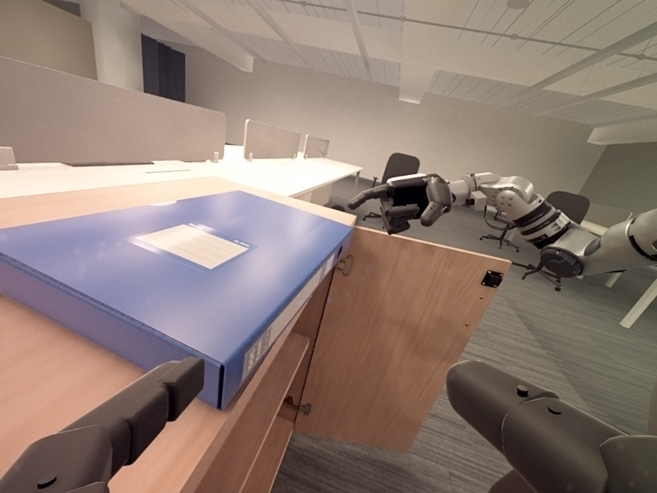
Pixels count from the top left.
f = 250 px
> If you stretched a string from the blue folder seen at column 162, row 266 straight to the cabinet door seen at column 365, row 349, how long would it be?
70.6 centimetres
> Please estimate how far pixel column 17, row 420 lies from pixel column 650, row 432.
52.9 centimetres
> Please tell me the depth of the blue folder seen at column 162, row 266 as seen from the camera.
19.9 centimetres
